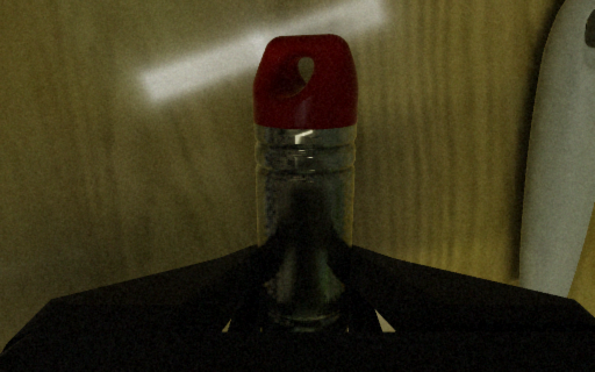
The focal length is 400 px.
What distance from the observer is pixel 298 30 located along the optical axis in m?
0.152

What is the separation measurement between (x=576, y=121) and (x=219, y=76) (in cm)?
13.3

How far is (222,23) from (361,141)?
0.072 meters

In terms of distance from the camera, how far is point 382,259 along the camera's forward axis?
0.088 metres

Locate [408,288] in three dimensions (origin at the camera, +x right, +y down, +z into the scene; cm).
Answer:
(1.7, 1.6, 6.2)

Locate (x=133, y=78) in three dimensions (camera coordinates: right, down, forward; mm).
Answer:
(-65, -42, 158)

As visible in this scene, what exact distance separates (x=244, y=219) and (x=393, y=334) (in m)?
0.141

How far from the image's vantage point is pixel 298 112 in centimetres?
8.8

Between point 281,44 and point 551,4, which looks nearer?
point 281,44

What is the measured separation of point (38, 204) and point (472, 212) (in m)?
0.193

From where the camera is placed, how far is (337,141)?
0.092 m

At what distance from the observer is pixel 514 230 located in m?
0.183

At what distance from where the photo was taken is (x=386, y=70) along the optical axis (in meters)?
0.157

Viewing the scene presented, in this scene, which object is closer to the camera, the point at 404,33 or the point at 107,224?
the point at 404,33

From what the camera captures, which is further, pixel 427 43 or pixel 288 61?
pixel 427 43

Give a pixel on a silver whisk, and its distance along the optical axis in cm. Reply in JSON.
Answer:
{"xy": [294, 288], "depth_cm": 10.1}

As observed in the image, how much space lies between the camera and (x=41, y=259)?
0.187 metres

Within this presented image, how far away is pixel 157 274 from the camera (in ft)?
0.227
